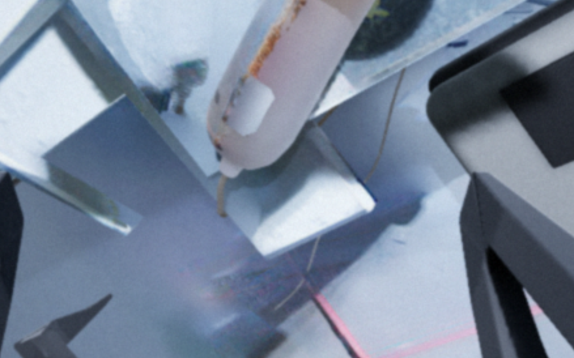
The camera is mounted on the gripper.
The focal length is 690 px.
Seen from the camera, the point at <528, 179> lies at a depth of 109.7 centimetres.
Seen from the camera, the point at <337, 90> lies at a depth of 48.7 centimetres.
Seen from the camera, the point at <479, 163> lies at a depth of 111.9 centimetres.
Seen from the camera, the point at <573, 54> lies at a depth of 96.0 centimetres.
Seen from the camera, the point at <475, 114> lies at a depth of 107.6 centimetres.
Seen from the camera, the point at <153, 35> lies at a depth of 53.2 centimetres.
